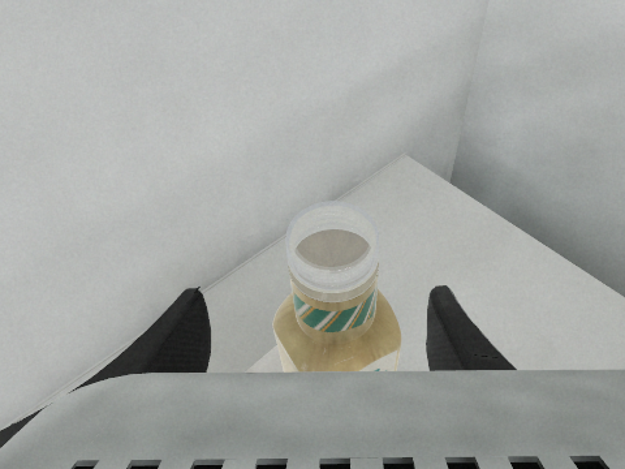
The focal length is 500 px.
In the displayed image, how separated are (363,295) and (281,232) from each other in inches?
17.30

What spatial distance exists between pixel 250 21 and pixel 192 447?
0.456 meters

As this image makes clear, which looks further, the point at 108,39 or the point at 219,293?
the point at 219,293

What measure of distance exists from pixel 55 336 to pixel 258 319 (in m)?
0.204

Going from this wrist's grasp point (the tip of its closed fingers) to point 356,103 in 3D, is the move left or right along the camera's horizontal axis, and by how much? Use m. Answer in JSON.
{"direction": "right", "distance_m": 0.052}

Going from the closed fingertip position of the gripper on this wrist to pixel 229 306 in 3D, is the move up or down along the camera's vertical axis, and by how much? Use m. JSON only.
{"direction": "down", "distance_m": 0.062}

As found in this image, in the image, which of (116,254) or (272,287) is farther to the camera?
(272,287)

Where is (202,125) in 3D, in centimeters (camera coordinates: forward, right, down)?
(46.5, -10.1, -10.0)

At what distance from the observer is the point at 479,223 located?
655mm

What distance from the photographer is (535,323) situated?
55.5cm

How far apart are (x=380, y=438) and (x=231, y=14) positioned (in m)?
0.444

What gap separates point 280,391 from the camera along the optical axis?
0.097ft

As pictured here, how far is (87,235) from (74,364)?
0.166 metres

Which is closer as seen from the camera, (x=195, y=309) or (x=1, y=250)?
(x=195, y=309)

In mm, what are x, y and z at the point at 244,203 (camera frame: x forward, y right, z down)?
(568, -77, -35)

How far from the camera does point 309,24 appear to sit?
1.570 feet

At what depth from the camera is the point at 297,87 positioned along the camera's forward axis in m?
0.518

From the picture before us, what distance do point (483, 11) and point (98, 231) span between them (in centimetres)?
56.6

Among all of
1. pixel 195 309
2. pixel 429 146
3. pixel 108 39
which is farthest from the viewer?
pixel 429 146

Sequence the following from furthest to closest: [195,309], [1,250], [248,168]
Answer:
[248,168]
[1,250]
[195,309]

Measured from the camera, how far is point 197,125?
46.1cm

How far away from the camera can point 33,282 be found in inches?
17.44

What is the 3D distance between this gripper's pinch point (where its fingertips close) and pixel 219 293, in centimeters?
47.2

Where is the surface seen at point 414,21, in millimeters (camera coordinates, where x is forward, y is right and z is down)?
(582, 122, -253)

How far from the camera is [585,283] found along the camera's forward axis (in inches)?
23.02

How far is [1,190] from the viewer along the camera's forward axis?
0.379 m

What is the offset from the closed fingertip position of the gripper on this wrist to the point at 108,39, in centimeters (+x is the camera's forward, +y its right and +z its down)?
(21.2, -14.7, -16.4)
